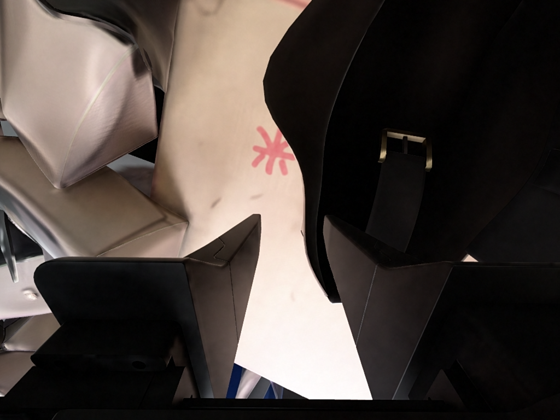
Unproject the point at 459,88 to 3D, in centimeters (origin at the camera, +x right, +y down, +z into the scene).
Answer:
(15.3, -10.4, 18.6)

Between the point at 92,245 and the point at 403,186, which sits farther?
the point at 92,245

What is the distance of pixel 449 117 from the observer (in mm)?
195

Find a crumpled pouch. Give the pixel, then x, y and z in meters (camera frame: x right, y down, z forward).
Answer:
(5, 232), at (-0.359, 0.029, 0.285)

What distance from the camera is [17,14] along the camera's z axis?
0.179 m

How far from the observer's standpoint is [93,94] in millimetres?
177

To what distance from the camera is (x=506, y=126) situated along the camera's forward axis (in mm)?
128

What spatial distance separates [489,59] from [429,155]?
0.435ft

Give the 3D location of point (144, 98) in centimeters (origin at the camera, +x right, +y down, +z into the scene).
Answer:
(-13.8, -11.4, 22.2)

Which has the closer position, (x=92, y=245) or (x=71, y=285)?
(x=71, y=285)

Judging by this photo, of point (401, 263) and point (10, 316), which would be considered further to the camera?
point (10, 316)

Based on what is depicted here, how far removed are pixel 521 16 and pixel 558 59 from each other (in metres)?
0.081

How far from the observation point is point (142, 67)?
0.189m

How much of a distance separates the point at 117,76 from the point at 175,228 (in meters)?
0.178

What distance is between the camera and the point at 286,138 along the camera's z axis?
120 mm

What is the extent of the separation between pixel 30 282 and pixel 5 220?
0.606 ft

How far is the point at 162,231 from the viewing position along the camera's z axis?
27.7 centimetres

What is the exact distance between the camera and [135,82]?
7.75 inches
